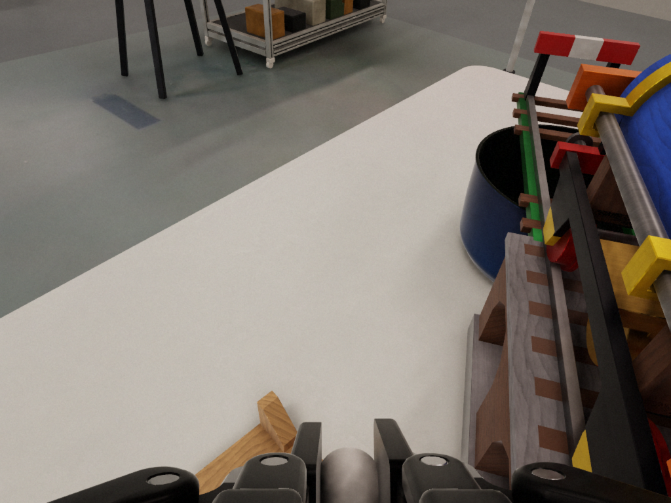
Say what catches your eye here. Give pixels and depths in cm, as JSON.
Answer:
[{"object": "straps", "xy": [630, 107], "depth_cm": 19.4}]

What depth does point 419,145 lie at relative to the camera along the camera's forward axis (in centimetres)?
58.7

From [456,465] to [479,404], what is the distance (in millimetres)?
237

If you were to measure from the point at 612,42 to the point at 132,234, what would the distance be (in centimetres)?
150.2

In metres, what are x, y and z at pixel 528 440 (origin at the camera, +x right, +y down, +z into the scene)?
(0.083, 0.082, 0.190)

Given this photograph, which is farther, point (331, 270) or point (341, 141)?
point (341, 141)

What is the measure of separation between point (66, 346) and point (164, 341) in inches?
2.88

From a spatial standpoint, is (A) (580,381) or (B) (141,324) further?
(B) (141,324)

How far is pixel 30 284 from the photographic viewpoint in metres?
1.35

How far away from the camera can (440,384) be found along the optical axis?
329mm

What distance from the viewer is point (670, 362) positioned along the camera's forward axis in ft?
0.42

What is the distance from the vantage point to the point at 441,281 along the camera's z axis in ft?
1.33

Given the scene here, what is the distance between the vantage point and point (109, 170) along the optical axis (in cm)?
181.6

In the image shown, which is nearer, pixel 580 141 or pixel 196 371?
pixel 580 141

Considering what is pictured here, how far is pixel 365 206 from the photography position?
0.48 m

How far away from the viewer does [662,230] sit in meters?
0.14

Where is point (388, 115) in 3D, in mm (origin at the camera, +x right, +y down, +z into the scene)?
(78, -199, 645)

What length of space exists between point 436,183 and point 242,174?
56.26 inches
